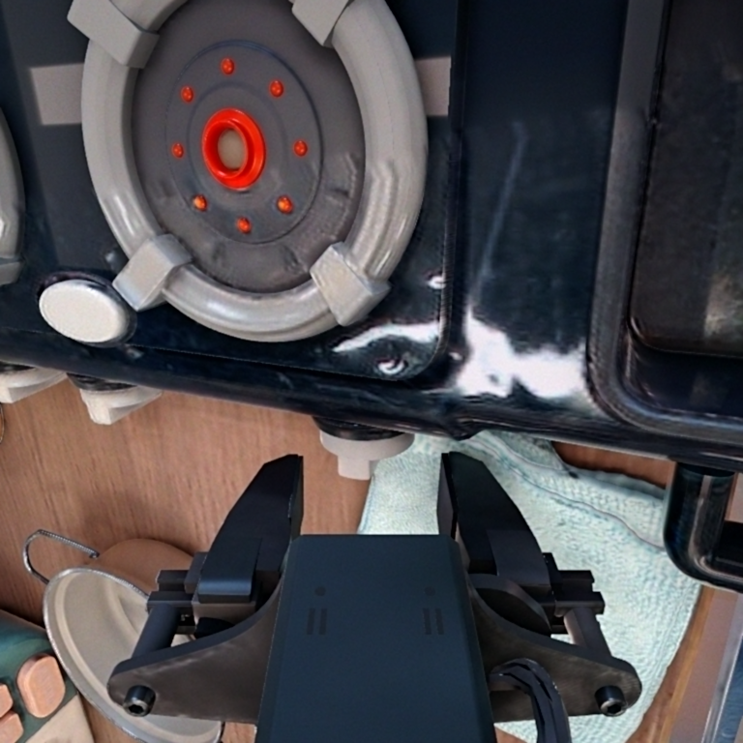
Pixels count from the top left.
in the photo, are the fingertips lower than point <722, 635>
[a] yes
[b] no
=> b
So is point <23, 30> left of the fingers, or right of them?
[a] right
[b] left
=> b
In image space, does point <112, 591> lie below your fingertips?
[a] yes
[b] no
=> a
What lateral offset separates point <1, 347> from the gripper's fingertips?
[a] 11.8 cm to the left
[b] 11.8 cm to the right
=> a
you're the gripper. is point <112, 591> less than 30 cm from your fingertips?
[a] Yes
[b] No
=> a
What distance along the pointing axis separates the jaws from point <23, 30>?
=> 1.7 cm
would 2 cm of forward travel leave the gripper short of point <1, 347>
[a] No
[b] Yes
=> b
